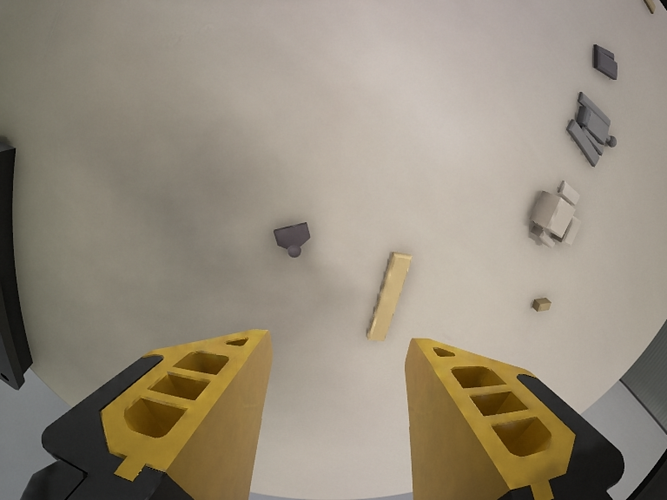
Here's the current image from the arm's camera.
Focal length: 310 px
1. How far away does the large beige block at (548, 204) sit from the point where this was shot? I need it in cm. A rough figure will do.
Maybe 14 centimeters.
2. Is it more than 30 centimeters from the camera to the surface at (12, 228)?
No.
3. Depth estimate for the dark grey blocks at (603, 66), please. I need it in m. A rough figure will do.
It's roughly 0.11 meters from the lens.
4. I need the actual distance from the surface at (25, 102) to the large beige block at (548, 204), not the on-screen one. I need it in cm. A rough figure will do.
Best guess: 29 centimeters.
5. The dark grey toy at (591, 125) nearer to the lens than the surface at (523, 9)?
No.
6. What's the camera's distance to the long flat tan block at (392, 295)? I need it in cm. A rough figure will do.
About 15 centimeters.
